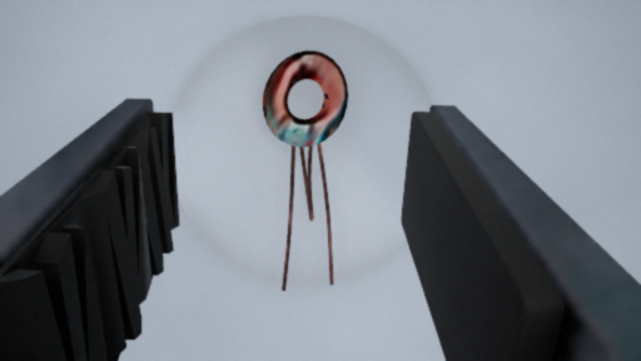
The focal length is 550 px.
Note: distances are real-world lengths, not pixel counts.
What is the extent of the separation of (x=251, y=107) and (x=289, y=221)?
42 mm

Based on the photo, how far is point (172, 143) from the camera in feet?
0.264

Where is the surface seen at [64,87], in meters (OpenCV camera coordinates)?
(-0.049, -0.018, 0.106)

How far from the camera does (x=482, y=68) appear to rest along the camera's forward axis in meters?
0.130

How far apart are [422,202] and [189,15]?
0.085 m

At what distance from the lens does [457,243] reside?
0.057m

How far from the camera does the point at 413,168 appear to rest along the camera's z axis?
8.0 cm

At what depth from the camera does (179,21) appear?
13.2 centimetres

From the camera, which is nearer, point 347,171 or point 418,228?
point 418,228

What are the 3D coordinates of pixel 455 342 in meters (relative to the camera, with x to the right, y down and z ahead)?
(0.014, 0.017, 0.057)

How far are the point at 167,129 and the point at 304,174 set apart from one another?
0.115 meters

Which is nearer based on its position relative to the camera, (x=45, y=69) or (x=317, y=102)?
(x=45, y=69)

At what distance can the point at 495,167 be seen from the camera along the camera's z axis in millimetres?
61

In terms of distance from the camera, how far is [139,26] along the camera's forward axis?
116 mm

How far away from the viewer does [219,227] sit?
0.200 metres

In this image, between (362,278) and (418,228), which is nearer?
(418,228)

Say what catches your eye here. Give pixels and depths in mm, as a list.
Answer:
- coil [301, 65]: 174 mm
